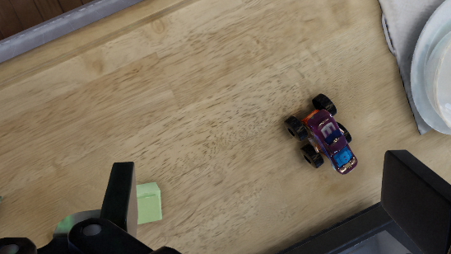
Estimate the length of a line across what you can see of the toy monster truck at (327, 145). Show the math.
Actual size ≈ 7.4 cm
Endpoints: (309, 114), (344, 174)
Apparent size = √((344 − 309)² + (174 − 114)²) = 69 px
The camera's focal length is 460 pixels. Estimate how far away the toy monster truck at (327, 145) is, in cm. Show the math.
Distance from the camera = focal length × actual size ÷ apparent size = 460 × 7.4 ÷ 69 = 49.3 cm
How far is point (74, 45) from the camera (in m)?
0.411
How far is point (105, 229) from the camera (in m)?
0.109
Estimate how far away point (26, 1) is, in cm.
123.2
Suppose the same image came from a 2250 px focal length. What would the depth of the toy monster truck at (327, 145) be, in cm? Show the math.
Distance from the camera = focal length × actual size ÷ apparent size = 2250 × 7.4 ÷ 69 = 241.3 cm
